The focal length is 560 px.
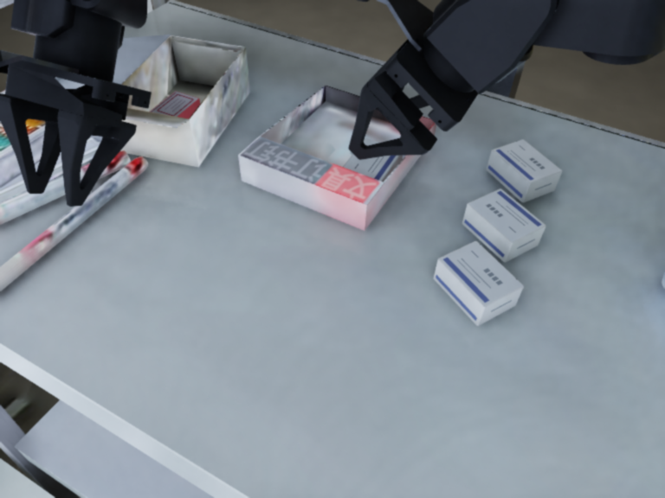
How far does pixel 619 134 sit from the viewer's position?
1.912 ft

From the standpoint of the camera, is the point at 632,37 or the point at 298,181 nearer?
the point at 632,37

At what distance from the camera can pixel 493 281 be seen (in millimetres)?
412

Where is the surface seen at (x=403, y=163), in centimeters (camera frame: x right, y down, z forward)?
(6.5, -7.8, 50.7)

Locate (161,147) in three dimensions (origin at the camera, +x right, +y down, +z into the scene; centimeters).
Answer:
(-16.1, -9.6, 52.5)

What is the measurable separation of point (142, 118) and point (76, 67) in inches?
3.52

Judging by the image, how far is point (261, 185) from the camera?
0.509 metres

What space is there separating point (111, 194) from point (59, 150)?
0.054 metres

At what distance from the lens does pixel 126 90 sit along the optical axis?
1.369 feet

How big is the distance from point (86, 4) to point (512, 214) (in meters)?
0.358

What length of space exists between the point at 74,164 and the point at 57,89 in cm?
5.5

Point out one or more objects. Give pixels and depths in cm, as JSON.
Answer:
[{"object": "slim whitish tube", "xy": [33, 256], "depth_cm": 43.9}, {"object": "white pack", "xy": [531, 173], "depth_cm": 49.8}]

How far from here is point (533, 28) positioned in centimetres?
34.1

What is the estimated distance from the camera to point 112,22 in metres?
0.414

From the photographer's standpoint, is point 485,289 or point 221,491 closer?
point 221,491

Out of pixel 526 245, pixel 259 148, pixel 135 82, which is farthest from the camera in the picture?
pixel 135 82

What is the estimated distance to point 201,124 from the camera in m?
0.517

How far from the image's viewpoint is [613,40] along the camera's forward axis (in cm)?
33.3
